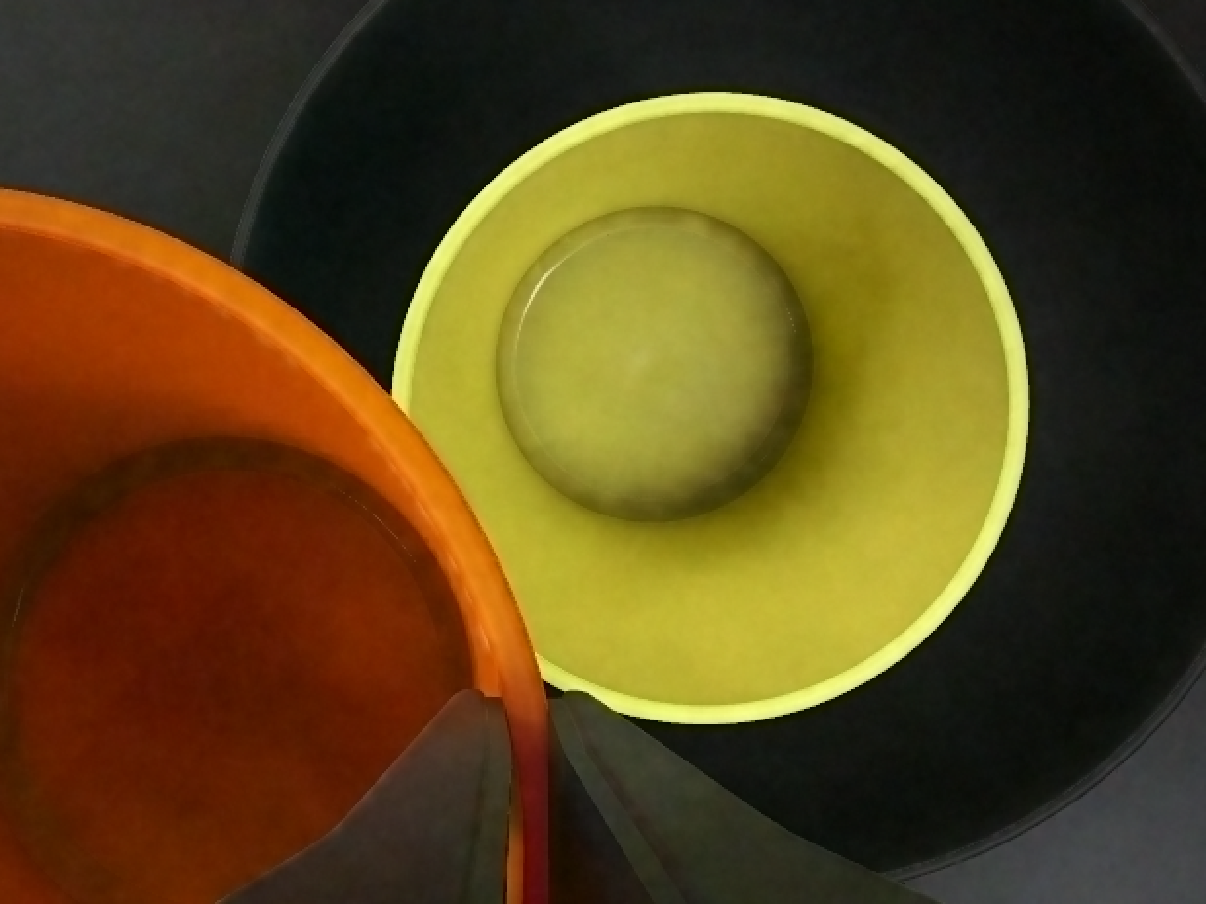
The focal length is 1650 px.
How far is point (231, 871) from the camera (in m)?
0.18
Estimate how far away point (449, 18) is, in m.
0.29
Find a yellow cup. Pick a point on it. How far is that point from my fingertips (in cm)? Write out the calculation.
Where the fingertips would meet: pixel (514, 747), depth ≈ 10.1 cm
Yellow cup: pixel (728, 313), depth ≈ 28.2 cm
Ahead = object depth - fingertip depth = 28.2 - 10.1 = 18.1 cm
Right of the fingertips ≈ 4.3 cm
Down from the fingertips ≈ -4.0 cm
Total distance = √(ahead² + right² + down²) = √(18.1² + 4.3² + (-4.0)²) = 19.0 cm
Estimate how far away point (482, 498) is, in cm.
24.0
